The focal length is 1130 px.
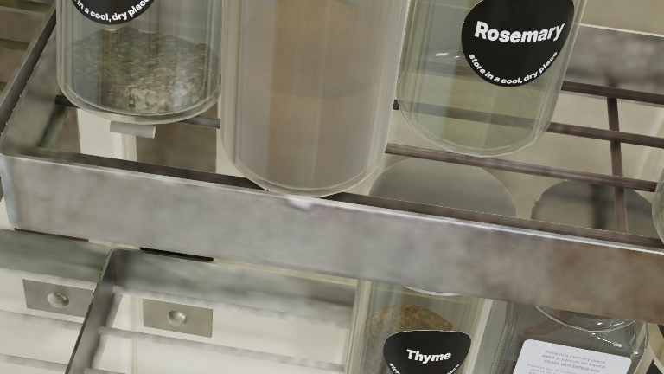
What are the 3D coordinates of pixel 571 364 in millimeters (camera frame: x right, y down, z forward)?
(67, 50, 320)

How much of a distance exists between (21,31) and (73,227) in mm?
96

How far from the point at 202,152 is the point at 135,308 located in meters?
0.092

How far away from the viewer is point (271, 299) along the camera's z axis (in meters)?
0.415

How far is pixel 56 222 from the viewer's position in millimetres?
276

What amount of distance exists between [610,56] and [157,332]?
0.696 feet

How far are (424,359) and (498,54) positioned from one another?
0.116m

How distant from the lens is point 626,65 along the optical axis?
0.324 m

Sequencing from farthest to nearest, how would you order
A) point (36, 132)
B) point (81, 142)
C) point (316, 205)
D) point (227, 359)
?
1. point (227, 359)
2. point (81, 142)
3. point (36, 132)
4. point (316, 205)

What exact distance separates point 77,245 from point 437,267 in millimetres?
182

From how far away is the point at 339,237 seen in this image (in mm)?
267

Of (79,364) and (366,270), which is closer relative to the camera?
(366,270)

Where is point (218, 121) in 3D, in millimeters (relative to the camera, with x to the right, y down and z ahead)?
(-30, -17, 302)

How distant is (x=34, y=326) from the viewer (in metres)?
0.451

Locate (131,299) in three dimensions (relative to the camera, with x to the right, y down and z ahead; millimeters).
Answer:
(-77, 43, 436)

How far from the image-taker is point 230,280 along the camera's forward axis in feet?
1.348

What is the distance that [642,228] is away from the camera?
30.9 centimetres

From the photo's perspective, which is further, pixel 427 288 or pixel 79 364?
pixel 79 364

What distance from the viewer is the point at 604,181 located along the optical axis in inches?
11.78

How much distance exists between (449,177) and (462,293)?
7.1cm

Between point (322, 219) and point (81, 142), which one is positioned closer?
point (322, 219)

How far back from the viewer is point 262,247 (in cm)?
27.3

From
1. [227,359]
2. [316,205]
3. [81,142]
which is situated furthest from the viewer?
[227,359]
